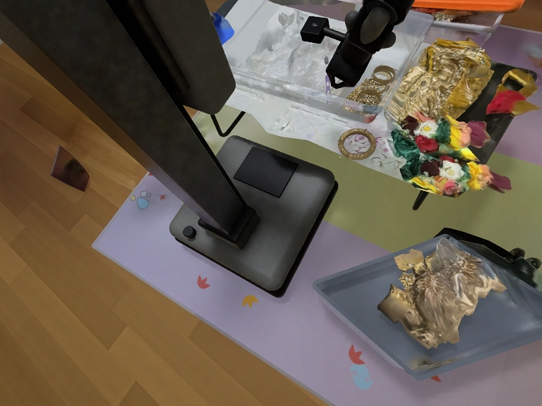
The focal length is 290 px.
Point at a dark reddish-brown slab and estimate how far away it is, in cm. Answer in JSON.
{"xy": [65, 164], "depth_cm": 150.0}
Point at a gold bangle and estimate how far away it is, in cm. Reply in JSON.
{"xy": [341, 148], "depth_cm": 80.3}
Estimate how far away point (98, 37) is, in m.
0.36
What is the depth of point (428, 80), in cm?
71.0
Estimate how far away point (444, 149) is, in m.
0.75
